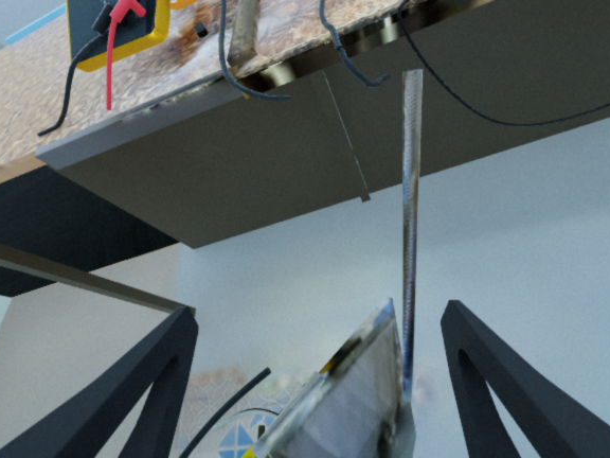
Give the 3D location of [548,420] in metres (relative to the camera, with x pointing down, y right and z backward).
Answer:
(0.037, 0.047, -0.053)

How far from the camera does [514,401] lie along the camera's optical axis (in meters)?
0.06

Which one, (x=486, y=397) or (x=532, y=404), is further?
(x=486, y=397)

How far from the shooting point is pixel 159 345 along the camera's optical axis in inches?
3.40

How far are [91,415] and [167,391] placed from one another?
3.1cm

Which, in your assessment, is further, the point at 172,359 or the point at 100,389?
the point at 172,359

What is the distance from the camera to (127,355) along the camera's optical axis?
8.1 centimetres

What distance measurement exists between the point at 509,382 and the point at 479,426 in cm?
2.6

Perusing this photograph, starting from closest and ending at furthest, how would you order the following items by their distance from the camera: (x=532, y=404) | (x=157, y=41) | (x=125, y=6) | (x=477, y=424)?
(x=532, y=404), (x=477, y=424), (x=125, y=6), (x=157, y=41)

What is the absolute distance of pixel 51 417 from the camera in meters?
0.07

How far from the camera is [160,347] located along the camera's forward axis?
8.7 cm

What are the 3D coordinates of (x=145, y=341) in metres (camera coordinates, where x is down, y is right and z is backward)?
(0.032, -0.044, -0.086)

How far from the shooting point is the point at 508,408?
0.07 metres

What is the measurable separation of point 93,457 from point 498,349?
0.314ft

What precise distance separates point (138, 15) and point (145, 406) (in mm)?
434

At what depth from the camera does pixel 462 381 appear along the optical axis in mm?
86

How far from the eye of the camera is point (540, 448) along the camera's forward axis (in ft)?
0.18

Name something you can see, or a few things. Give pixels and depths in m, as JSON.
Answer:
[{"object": "black cord", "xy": [350, 63], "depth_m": 0.284}, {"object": "power cord", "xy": [280, 95], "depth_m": 0.340}, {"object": "yellow multimeter", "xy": [87, 17], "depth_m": 0.391}]
